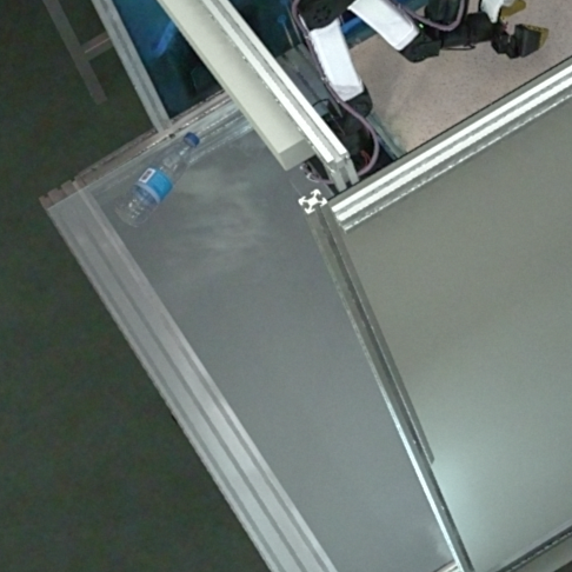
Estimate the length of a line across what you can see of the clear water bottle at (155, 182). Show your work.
Real size ≈ 20.6 cm
Endpoints: (123, 220), (191, 140)
Size in pixels = √((191 − 123)² + (220 − 140)²) = 105 px
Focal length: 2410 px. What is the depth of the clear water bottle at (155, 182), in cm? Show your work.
Distance from the camera = focal length × real size ÷ size in pixels = 2410 × 20.6 ÷ 105 = 472.8 cm
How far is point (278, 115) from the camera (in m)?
3.225
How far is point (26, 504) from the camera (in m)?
5.146
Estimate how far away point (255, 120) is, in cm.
323.1
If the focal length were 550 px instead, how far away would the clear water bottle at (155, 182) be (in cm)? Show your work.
Distance from the camera = focal length × real size ÷ size in pixels = 550 × 20.6 ÷ 105 = 107.9 cm
